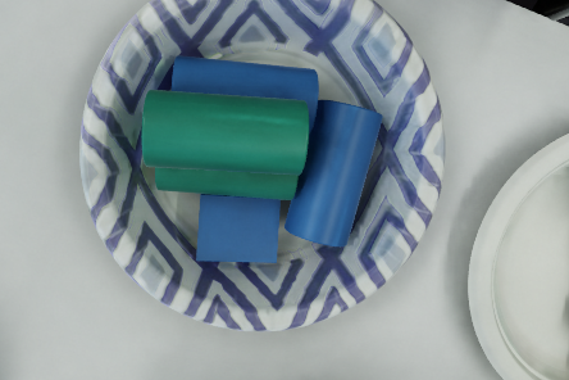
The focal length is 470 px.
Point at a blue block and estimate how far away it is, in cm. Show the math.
Pixel: (344, 154)
Edges: (314, 242), (351, 105)
Apparent span = sqrt((351 - 314)^2 + (242 - 105)^2) = 142 px
Actual span: about 5.9 cm
Distance = focal length * actual span / apparent span = 470 * 5.9 / 142 = 19.5 cm
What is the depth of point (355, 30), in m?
0.191
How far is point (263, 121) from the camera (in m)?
0.171
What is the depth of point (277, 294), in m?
0.208
